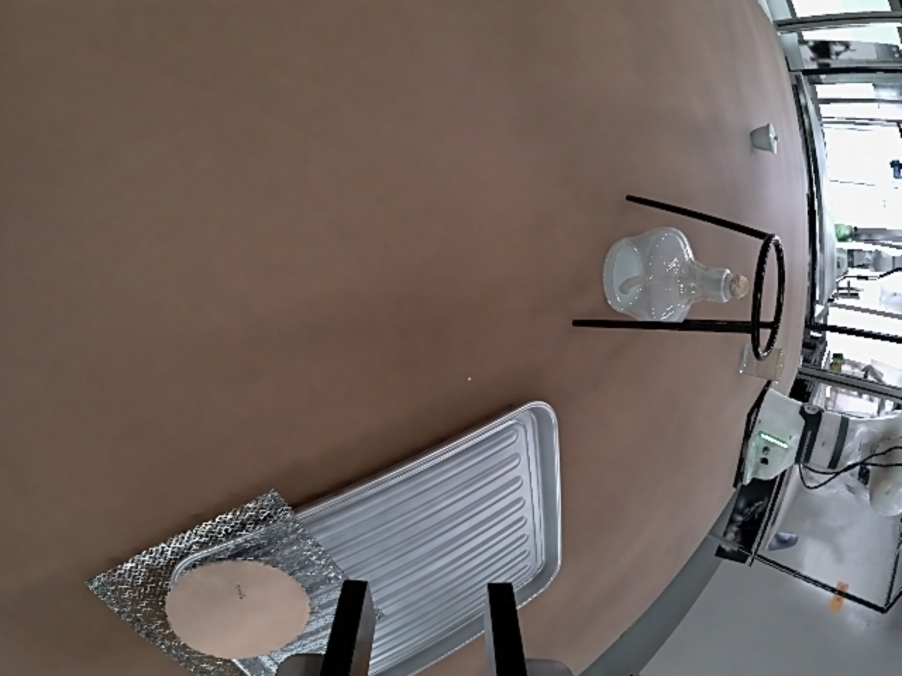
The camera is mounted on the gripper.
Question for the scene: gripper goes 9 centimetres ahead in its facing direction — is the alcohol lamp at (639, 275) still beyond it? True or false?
true

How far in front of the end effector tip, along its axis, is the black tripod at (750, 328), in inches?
4.0

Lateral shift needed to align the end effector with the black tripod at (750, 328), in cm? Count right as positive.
17.7

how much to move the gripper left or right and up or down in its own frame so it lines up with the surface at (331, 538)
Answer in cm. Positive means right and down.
(-6.0, 5.9)

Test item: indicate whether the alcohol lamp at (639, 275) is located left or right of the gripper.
right

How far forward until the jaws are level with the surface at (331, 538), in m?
0.084

